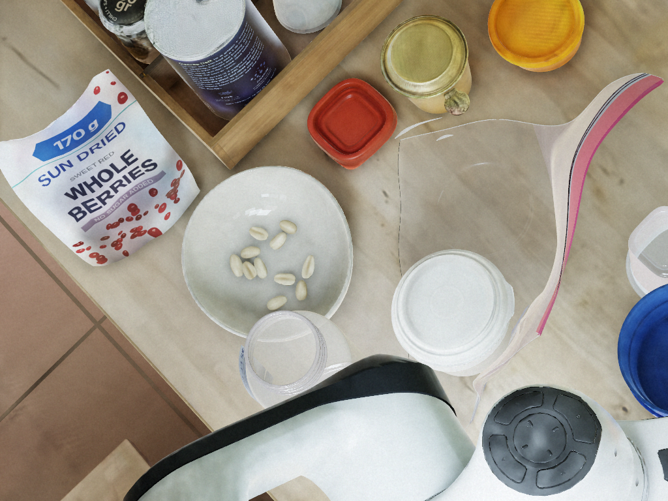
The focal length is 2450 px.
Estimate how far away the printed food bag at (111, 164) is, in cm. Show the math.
Actual size ≈ 12.3 cm
Edge pixels: (39, 220), (157, 129)
Size in the image = √((157 - 39)² + (220 - 129)²) = 149 px
Depth = focal length × actual size / size in the image = 2450 × 12.3 / 149 = 202.2 cm
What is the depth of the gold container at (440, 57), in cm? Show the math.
Actual size ≈ 8.1 cm
Edge pixels: (422, 110), (430, 14)
Size in the image = √((430 - 422)² + (110 - 14)²) = 96 px
Depth = focal length × actual size / size in the image = 2450 × 8.1 / 96 = 206.7 cm
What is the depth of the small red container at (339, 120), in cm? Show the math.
Actual size ≈ 6.8 cm
Edge pixels: (323, 150), (380, 93)
Size in the image = √((380 - 323)² + (150 - 93)²) = 81 px
Depth = focal length × actual size / size in the image = 2450 × 6.8 / 81 = 205.7 cm
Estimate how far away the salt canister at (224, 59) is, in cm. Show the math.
Actual size ≈ 8.4 cm
Edge pixels: (191, 88), (267, 23)
Size in the image = √((267 - 191)² + (88 - 23)²) = 100 px
Depth = focal length × actual size / size in the image = 2450 × 8.4 / 100 = 205.8 cm
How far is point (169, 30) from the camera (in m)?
1.983
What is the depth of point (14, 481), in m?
3.055
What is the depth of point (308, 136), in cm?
208.8
